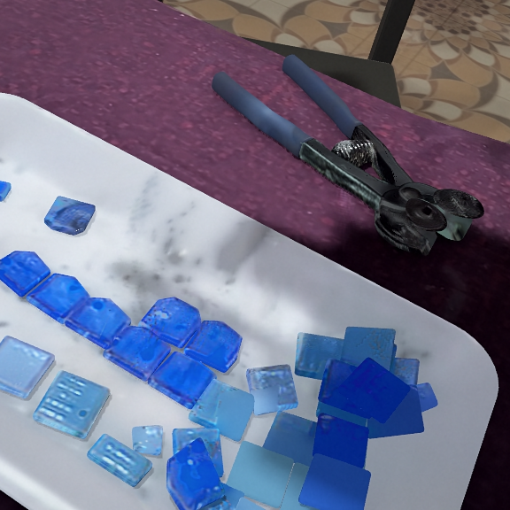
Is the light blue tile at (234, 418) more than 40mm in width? No.
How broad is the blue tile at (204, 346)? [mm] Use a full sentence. The blue tile at (204, 346) is approximately 20mm in width.
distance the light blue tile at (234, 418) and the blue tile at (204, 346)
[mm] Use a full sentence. The segment joining the light blue tile at (234, 418) and the blue tile at (204, 346) has a length of 33mm.
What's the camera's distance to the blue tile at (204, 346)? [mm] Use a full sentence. The depth at the blue tile at (204, 346) is 275mm.
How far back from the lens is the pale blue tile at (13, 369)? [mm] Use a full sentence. Relative to the camera, the pale blue tile at (13, 369) sits at a depth of 255mm.
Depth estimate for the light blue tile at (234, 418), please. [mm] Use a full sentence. The estimated depth of the light blue tile at (234, 418) from the camera is 255mm.
